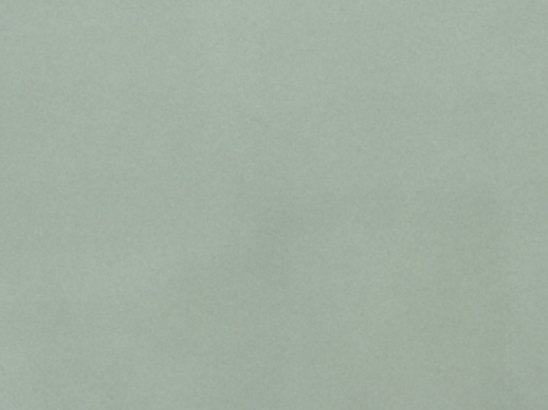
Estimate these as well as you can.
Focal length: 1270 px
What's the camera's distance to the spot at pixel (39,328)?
Roughly 0.11 m from the viewpoint.
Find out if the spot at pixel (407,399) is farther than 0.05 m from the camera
Yep.
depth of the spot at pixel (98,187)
0.11 m, roughly.
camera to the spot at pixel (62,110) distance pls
The spot at pixel (62,110) sits about 0.11 m away.
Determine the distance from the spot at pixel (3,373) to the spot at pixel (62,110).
They're about 0.02 m apart.
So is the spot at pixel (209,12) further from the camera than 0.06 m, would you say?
Yep.
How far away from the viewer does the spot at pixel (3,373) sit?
It's about 0.11 m away.
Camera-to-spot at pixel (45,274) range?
Somewhere near 0.11 m.
